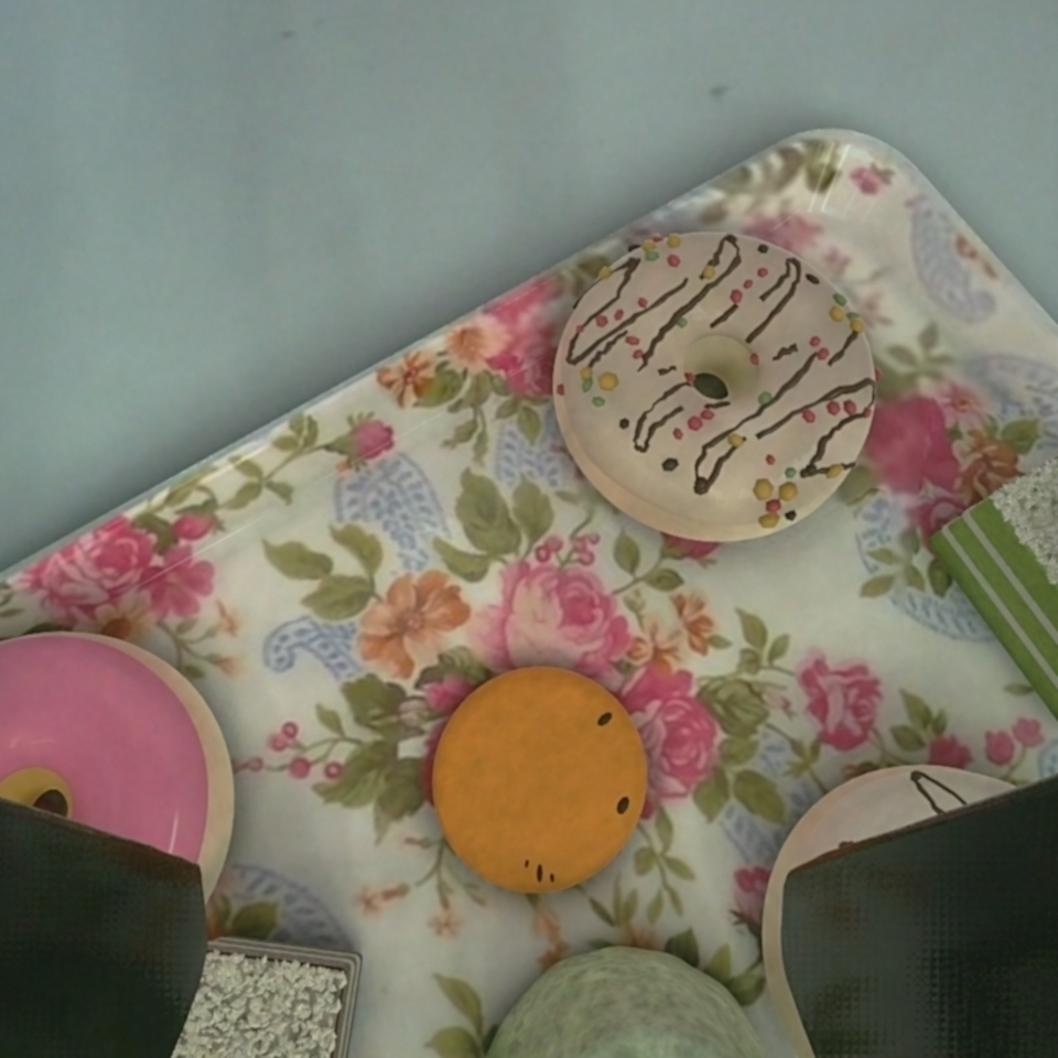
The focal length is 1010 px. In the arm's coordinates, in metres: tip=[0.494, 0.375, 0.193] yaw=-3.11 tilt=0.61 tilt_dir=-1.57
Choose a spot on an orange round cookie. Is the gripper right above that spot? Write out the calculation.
Orange round cookie: pixel (538, 741)
Going straight down, the gripper lands at: (473, 840)
Error right in the picture ≈ 0.013 m
Error up in the picture ≈ 0.020 m
Picture right, in the arm's axes = (cos(yaw), sin(yaw)) = (cos(-3.11), sin(-3.11)) = (-1.000, -0.032)
Picture up, in the arm's axes = (-sin(yaw), cos(yaw)) = (0.032, -1.000)
Move = error right * picture right + error up * picture up = 0.013 * (-1.000, -0.032) + 0.020 * (0.032, -1.000) = (-0.012, -0.020) m
New position = tip + move = (0.494, 0.375) + (-0.012, -0.020) = (0.482, 0.355) m
Length of the move = sqrt((-0.012)^2 + (-0.020)^2) = 0.023 m
Lined up (within 0.02 m)? 0.023 >= 0.02, so no
